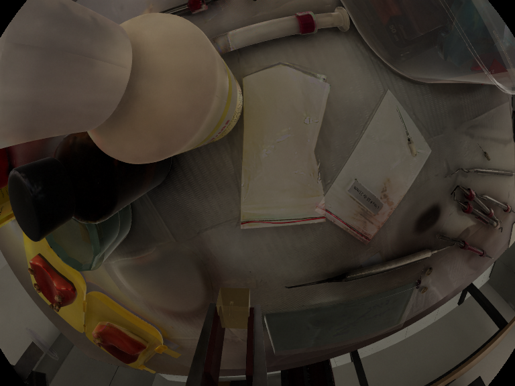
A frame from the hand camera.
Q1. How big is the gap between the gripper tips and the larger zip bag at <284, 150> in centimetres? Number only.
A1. 9.9

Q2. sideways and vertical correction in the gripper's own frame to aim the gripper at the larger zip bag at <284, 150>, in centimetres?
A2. 2.7 to the right, 8.9 up

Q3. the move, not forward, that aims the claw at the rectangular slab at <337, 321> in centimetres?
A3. 8.3 to the right, 5.3 down

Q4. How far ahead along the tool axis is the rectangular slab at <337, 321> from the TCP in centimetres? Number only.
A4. 2.8

